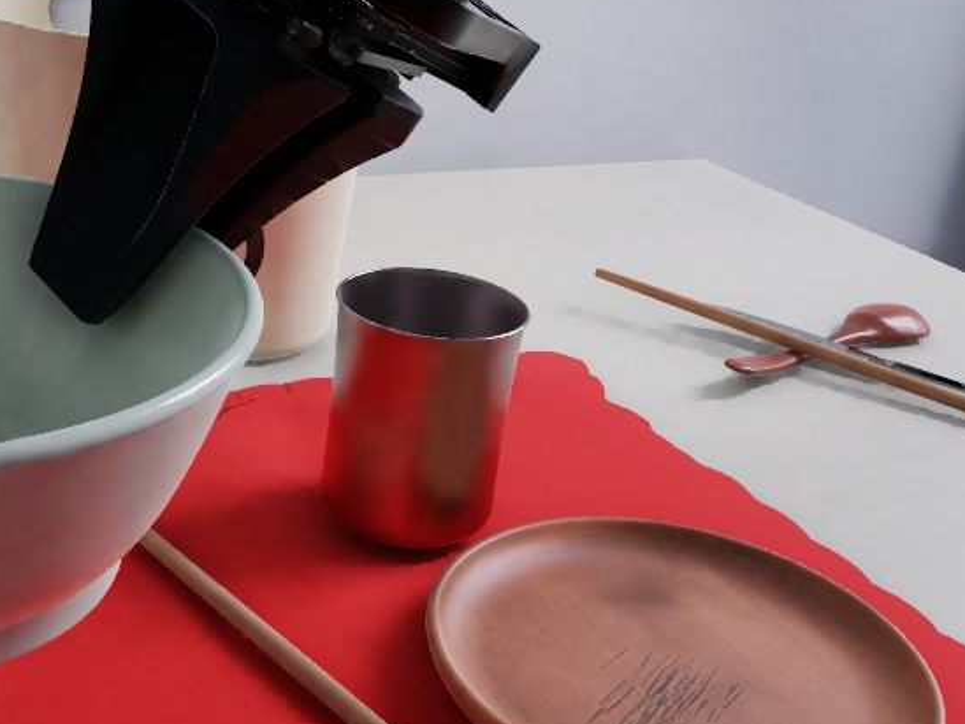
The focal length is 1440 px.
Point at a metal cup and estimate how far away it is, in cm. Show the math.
Location: (436, 333)
Endpoints: (412, 548), (436, 268)
Size in pixels = √((436 − 412)² + (548 − 268)²) = 281 px
Actual size ≈ 10.1 cm
Distance = focal length × actual size ÷ size in pixels = 1440 × 10.1 ÷ 281 = 51.8 cm
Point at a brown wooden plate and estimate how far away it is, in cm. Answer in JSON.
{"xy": [819, 680], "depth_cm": 43.9}
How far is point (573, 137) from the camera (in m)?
1.00
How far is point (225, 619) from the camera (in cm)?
45.1
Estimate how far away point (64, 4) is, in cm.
79.1
